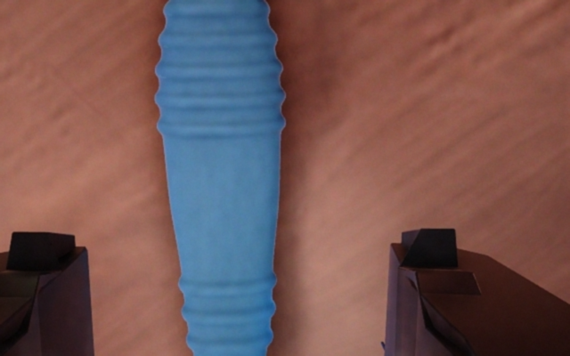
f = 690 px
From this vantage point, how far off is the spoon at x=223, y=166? 128mm.
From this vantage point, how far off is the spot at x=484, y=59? 136mm.
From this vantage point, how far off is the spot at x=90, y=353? 89mm.
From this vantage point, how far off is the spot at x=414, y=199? 142mm.
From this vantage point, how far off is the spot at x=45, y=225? 141mm.
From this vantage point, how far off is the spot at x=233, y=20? 115mm.
